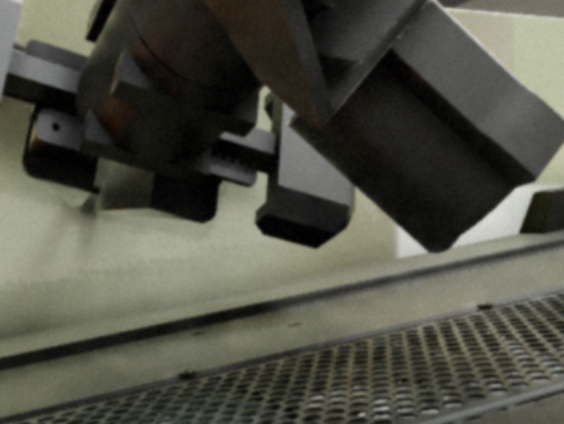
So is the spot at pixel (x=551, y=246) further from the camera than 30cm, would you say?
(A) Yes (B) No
(A) Yes
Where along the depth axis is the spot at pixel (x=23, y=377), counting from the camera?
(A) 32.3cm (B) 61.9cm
(A) 32.3cm
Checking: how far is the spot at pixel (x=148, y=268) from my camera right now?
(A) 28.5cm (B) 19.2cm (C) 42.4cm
(C) 42.4cm
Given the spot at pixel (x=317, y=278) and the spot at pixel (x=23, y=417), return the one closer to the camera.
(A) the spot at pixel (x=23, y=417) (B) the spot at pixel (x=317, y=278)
(A) the spot at pixel (x=23, y=417)
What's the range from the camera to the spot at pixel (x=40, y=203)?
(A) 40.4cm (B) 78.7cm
(A) 40.4cm
